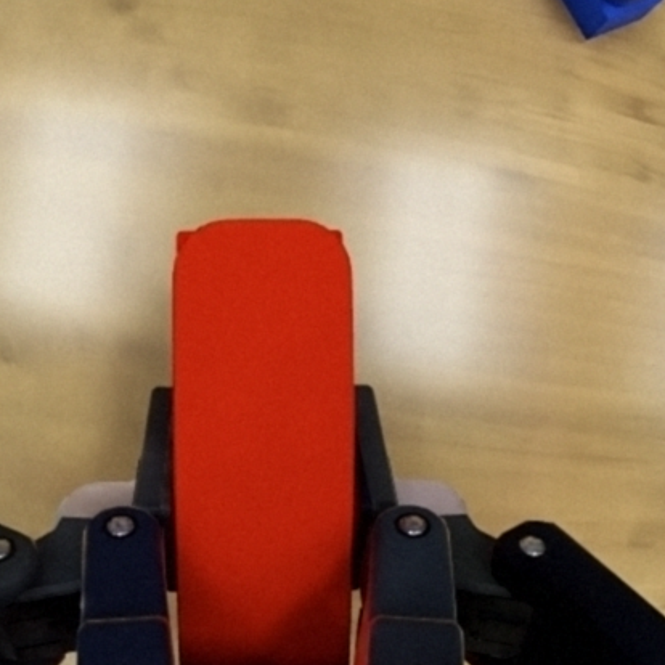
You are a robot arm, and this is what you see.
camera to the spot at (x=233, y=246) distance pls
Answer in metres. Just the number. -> 0.105
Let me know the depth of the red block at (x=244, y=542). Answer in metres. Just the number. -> 0.104
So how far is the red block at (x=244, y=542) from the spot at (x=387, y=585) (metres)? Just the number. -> 0.025
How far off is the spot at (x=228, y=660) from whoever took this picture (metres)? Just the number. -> 0.103
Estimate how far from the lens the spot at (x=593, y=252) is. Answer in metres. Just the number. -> 0.226
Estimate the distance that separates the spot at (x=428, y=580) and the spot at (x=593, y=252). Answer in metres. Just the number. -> 0.167
